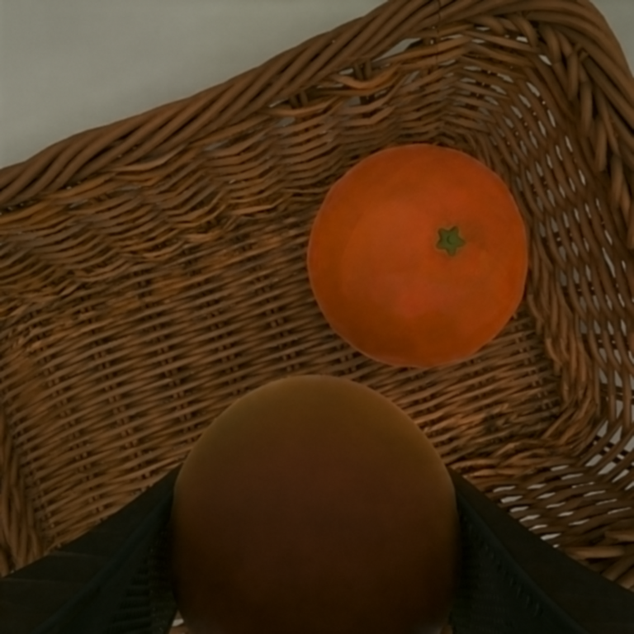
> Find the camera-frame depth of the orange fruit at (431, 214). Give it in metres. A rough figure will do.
0.12 m
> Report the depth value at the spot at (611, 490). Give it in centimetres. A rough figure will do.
15 cm
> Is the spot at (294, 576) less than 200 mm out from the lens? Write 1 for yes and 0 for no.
1
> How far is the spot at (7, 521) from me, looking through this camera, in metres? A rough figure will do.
0.17 m
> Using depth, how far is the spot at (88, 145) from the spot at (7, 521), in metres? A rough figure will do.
0.15 m
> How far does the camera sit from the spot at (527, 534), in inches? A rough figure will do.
3 in
